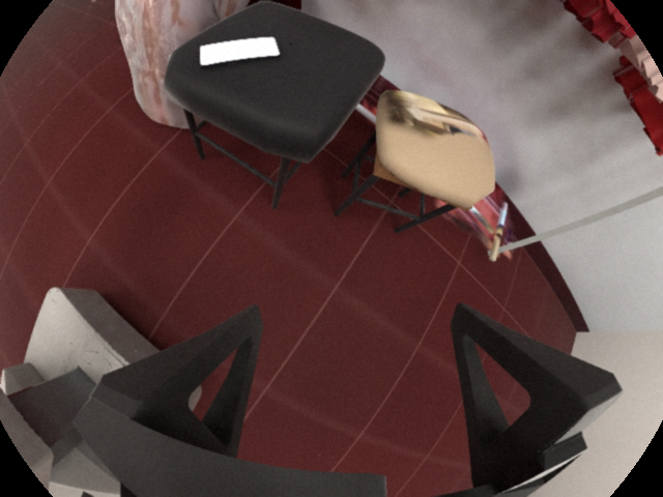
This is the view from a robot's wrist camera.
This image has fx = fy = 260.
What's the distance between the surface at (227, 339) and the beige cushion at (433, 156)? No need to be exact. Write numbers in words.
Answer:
Fifty-three centimetres
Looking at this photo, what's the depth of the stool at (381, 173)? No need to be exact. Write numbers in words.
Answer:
Fifty-three centimetres
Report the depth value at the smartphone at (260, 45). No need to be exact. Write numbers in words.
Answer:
Forty centimetres
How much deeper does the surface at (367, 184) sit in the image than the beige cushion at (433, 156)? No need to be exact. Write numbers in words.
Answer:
Thirteen centimetres
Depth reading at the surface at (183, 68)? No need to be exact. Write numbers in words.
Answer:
Thirty-six centimetres
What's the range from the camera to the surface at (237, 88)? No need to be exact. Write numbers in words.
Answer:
Thirty-eight centimetres
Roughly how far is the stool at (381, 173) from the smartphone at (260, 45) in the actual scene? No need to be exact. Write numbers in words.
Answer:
Thirty-eight centimetres
